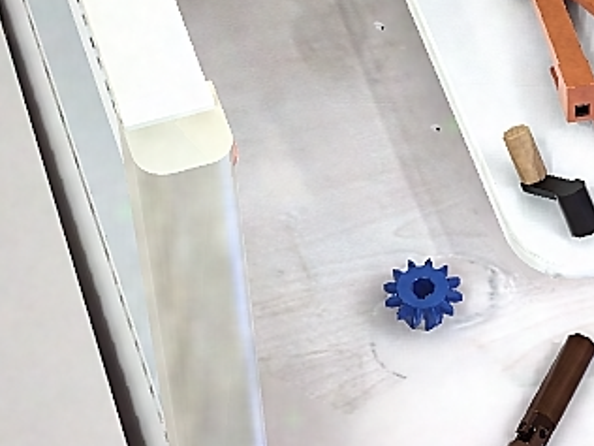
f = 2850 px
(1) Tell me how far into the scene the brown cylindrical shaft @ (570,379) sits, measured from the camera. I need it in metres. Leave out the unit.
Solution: 1.80
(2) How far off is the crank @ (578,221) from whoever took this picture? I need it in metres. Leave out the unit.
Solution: 1.80
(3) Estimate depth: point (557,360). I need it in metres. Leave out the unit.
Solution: 1.81
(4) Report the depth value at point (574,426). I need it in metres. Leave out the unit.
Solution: 1.80
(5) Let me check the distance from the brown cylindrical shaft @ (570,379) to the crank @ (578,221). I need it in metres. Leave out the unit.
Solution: 0.10
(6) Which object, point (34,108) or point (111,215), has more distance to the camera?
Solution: point (34,108)
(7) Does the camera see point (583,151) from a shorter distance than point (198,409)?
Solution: Nope
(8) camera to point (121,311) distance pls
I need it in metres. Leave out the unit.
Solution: 1.76
